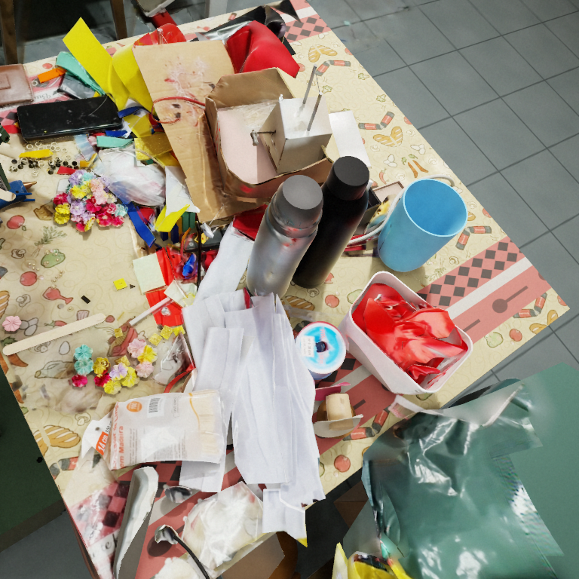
Looking at this photo, would you say point (425,572) is nearer to the camera than the flat cardboard sheet at (206,65)?
Answer:
yes
between point (419,203) and point (13,494) which is further from camera
Answer:
point (13,494)
How far is it from point (419,203) over to the flat cardboard sheet at (206,65)?
Answer:
about 42.8cm
Where along the depth axis is the white fabric at (206,317), counting from the camera?
Answer:
about 69.7cm
Who's closer to the camera, point (294,148) or point (273,516)?
Answer:
point (273,516)
Identify whichever of point (145,436) and point (336,134) lies farther from the camera.
Answer:
point (336,134)
